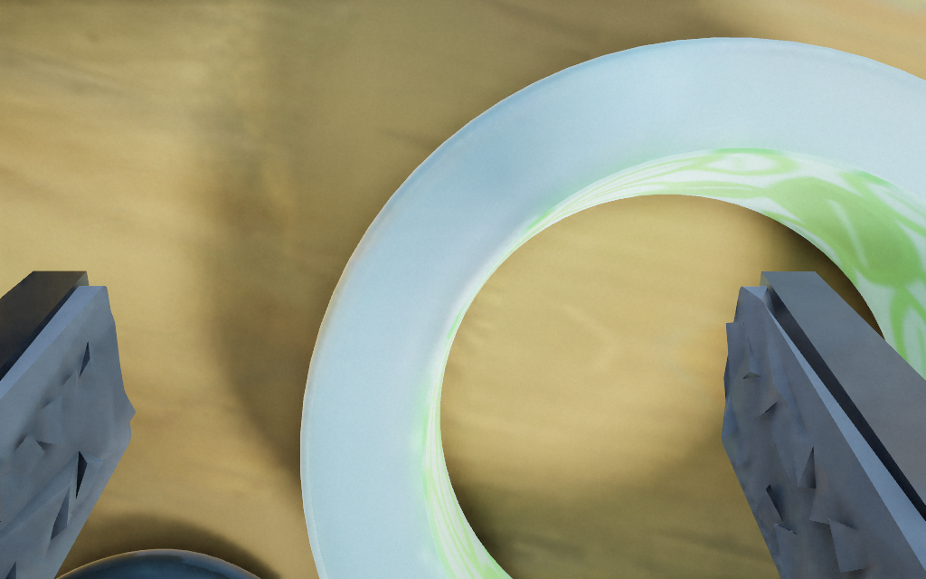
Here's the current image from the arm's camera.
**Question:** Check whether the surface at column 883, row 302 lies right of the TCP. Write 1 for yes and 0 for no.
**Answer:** 1

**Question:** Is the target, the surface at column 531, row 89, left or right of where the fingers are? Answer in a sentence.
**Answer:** From the hand's current position, the surface at column 531, row 89 is to the right.

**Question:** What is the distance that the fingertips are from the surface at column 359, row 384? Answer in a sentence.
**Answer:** The gap between the jaw tips and the surface at column 359, row 384 is about 35 mm.

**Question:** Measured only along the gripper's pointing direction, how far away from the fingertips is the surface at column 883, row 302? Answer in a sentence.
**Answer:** The approach-axis offset between the TCP and the surface at column 883, row 302 is 69 mm.

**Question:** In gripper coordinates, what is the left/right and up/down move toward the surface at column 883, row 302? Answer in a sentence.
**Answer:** The sideways and vertical offset from the gripper's axis to the surface at column 883, row 302 is 70 mm to the right and 27 mm down.

